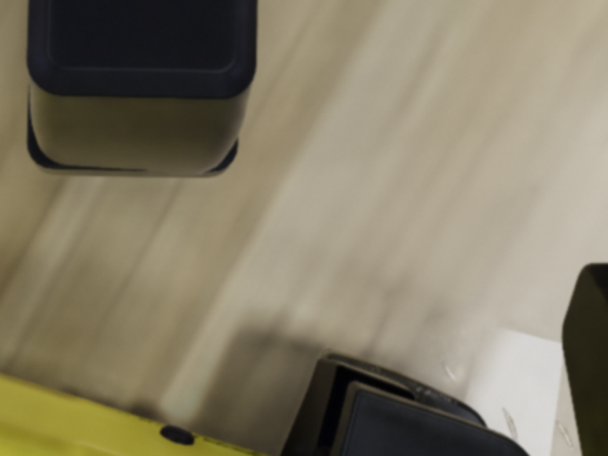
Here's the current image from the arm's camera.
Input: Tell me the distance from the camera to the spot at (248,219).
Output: I'd estimate 0.246 m.
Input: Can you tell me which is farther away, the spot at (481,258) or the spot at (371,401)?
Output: It's the spot at (481,258).
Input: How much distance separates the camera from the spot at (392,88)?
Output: Depth: 0.248 m.
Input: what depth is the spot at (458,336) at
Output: Around 0.255 m.
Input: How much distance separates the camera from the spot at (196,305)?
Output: Around 0.246 m.
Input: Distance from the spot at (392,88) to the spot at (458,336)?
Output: About 0.049 m apart.
